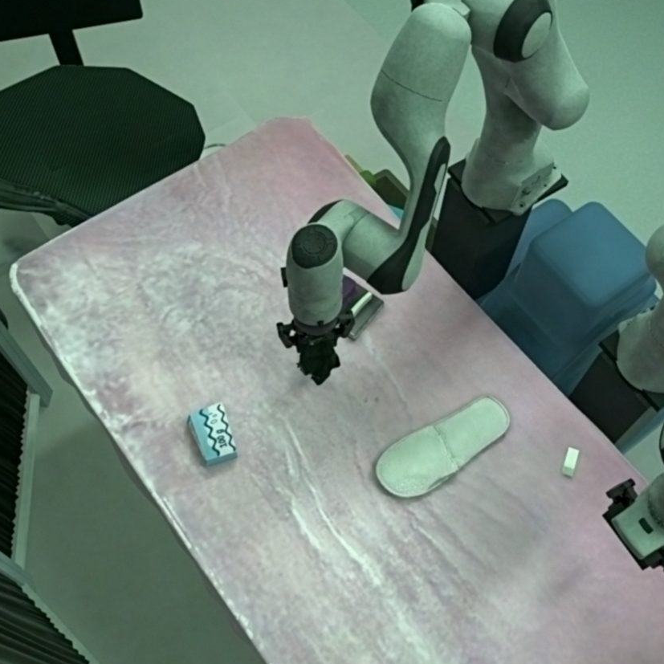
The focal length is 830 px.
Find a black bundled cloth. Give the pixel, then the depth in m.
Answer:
[311,357], 1.468 m

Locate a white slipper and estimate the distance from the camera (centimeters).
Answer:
(440, 453), 149.1 centimeters

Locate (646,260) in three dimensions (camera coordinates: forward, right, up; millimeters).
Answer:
(1306, 506, 115)

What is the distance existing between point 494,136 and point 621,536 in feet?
2.640

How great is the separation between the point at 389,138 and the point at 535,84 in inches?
14.21

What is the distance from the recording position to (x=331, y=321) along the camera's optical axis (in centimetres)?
136.9

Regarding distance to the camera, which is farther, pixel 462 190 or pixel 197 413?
pixel 462 190

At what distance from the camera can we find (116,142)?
2.158 meters

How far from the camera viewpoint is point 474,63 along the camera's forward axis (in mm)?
2935

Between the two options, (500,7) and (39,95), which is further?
(39,95)

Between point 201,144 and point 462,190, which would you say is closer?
point 462,190

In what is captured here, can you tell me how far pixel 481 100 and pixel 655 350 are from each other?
5.339 ft

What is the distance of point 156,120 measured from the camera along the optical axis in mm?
2194

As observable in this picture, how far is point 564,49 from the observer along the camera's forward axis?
1369 millimetres

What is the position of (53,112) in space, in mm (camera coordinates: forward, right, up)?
(2199, -732, 577)

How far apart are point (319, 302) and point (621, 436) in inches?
30.82

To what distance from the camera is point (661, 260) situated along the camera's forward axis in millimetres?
1271

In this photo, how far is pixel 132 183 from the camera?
6.889 ft

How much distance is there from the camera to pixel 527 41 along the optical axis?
1.125m
